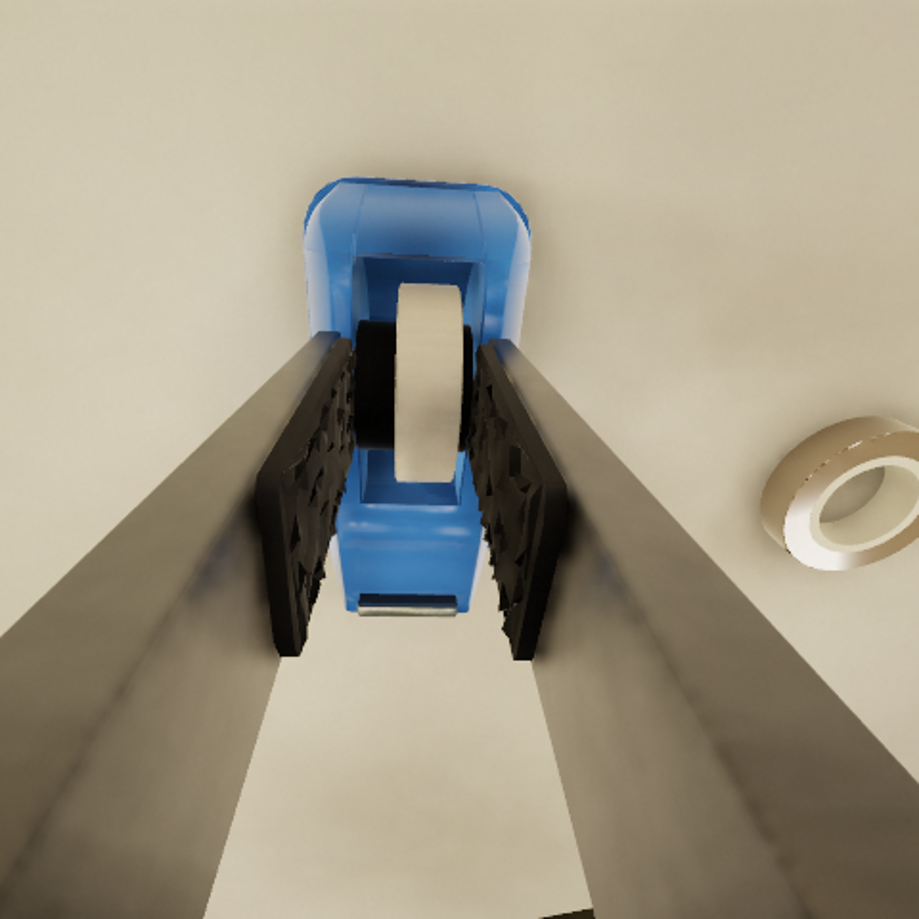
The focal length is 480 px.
Input: What is the depth gap between the gripper fingertips and the tan tape roll @ <791, 502>, along the approach direction only?
A) 3.5 centimetres B) 0.8 centimetres C) 1.7 centimetres
Output: A) 3.5 centimetres
Input: Left or right of the gripper: the tan tape roll @ <791, 502>?
A) right B) left
Output: A) right
